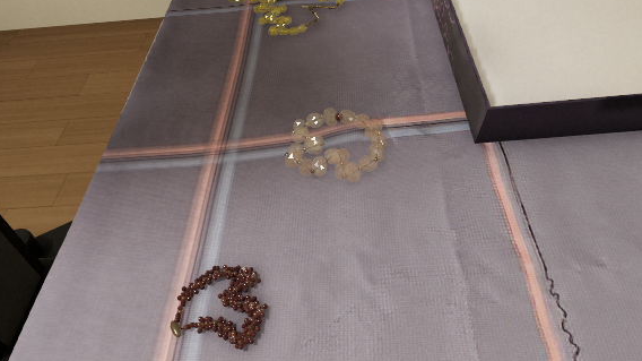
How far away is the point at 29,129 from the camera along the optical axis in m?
1.657

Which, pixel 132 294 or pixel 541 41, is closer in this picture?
pixel 132 294

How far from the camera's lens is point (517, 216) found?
275mm

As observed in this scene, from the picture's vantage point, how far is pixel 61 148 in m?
1.575

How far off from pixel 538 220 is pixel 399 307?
0.296 feet

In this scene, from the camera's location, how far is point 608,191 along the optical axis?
0.280m

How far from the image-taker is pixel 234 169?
0.324 metres

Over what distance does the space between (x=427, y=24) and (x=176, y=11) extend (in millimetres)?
225

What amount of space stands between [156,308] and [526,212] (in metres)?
0.196

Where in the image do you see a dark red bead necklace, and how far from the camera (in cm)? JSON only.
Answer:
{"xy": [250, 274], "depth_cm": 26.5}

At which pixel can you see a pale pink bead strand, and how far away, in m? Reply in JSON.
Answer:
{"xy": [291, 158], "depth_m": 0.313}

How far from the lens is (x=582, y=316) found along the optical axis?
23.3cm

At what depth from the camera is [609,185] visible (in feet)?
0.928

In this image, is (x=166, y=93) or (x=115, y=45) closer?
(x=166, y=93)

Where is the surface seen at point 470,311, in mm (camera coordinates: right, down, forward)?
(69, 61, 241)

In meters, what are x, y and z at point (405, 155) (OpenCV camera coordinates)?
(0.051, -0.015, 0.316)

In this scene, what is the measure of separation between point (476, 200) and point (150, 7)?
2030mm

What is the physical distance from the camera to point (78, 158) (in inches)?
60.38

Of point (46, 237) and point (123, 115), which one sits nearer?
point (123, 115)
